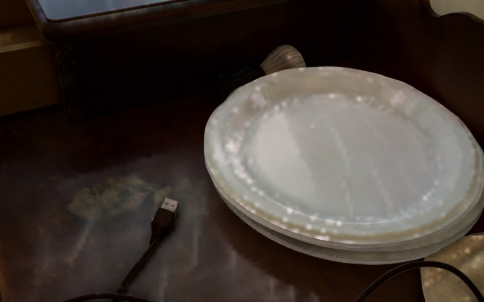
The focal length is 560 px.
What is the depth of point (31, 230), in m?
0.475
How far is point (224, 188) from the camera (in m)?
0.471
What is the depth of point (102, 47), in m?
0.559
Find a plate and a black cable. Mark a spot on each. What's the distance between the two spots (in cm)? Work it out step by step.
Plate: pixel (381, 179), depth ≈ 50.2 cm
Black cable: pixel (164, 227), depth ≈ 47.1 cm
Difference across the image ≈ 19.4 cm
Depth difference = 50.2 − 47.1 = 3.1 cm
Distance = √(difference across the image² + depth difference²) = √(19.4² + 3.1²) = 19.6 cm
